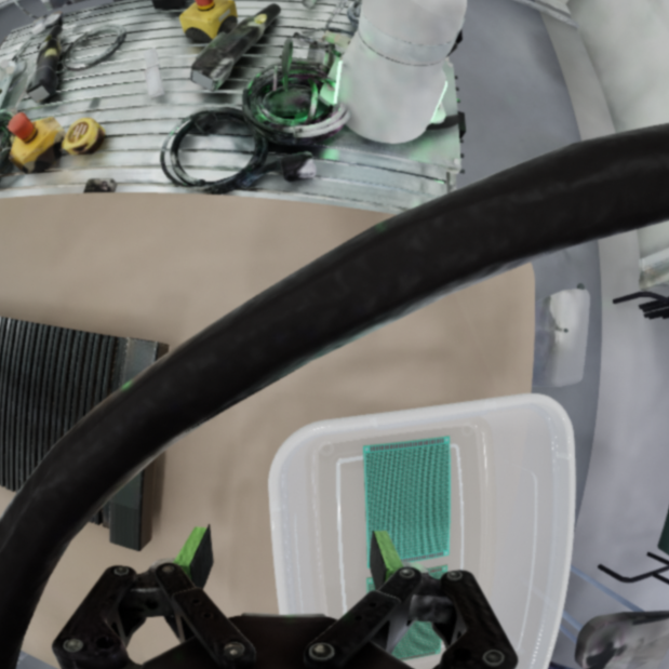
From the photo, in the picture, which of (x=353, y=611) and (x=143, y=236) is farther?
(x=143, y=236)

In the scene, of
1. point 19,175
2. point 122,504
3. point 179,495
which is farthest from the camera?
point 19,175

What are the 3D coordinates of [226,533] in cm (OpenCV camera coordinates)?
(-9.6, 18.2, 30.2)

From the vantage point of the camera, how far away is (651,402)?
131.7 centimetres

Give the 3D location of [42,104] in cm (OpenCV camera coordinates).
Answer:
(-53.8, -44.0, 46.4)

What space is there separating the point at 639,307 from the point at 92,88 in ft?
6.800

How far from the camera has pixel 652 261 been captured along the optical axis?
4.264 feet

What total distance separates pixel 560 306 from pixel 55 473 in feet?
4.408

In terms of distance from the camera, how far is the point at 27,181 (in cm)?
45.0

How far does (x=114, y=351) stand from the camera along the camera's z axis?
28.9 centimetres

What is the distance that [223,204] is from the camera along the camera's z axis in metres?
0.337

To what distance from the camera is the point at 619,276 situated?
1369mm

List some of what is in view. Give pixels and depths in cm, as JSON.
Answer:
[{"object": "emergency stop button", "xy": [221, 17], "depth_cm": 45.9}, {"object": "tape measure", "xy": [87, 141], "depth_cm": 43.1}]

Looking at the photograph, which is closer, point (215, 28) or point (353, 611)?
point (353, 611)

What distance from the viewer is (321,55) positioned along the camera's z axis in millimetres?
507

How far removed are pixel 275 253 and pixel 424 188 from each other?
279 mm

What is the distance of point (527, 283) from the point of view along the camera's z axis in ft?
1.160
